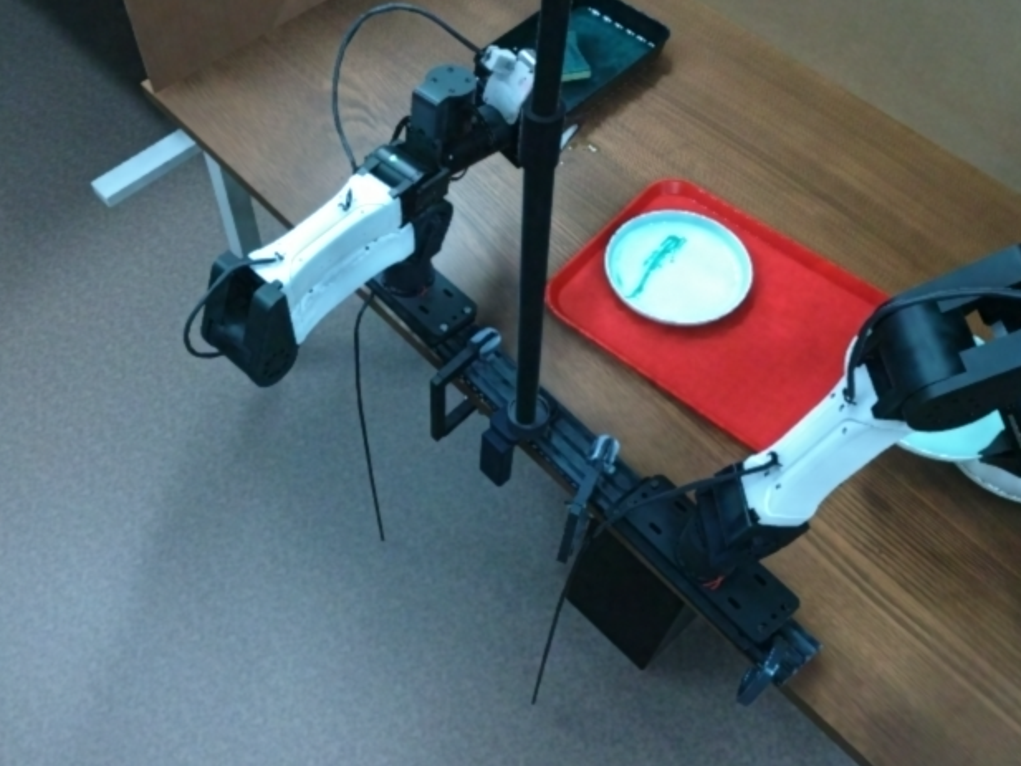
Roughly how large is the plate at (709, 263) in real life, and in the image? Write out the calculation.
Actual span ≈ 18.5 cm
Edge pixels: (605, 268), (750, 268)
Apparent span = 750 - 605 = 145 px
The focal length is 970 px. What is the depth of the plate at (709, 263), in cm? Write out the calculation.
Distance = focal length × actual span / apparent span = 970 × 18.5 / 145 = 123.8 cm
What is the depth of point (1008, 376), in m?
0.669
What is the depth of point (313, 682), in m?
1.765
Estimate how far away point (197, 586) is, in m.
1.870
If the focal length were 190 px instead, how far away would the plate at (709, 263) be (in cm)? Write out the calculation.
Distance = focal length × actual span / apparent span = 190 × 18.5 / 145 = 24.2 cm
